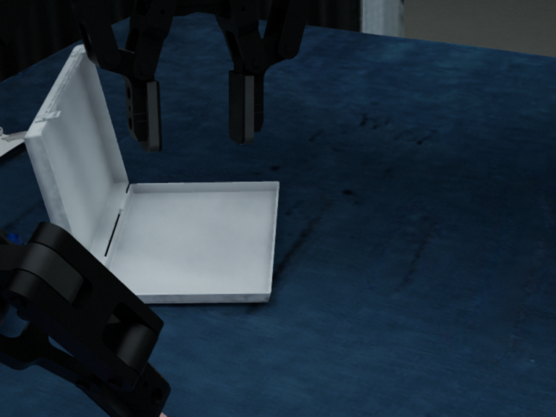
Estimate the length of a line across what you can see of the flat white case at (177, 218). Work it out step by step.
Real span ≈ 15.8 cm
Opposite edges: (34, 118), (271, 284)
Span in the image = √((271 − 34)² + (284 − 118)²) = 289 px
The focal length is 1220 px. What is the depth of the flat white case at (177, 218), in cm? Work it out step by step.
Distance from the camera = focal length × real span ÷ span in the image = 1220 × 15.8 ÷ 289 = 66.7 cm
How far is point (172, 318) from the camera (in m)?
0.645
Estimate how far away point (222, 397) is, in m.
0.580
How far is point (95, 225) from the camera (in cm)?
71.6
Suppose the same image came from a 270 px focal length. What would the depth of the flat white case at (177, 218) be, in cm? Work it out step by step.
Distance from the camera = focal length × real span ÷ span in the image = 270 × 15.8 ÷ 289 = 14.8 cm
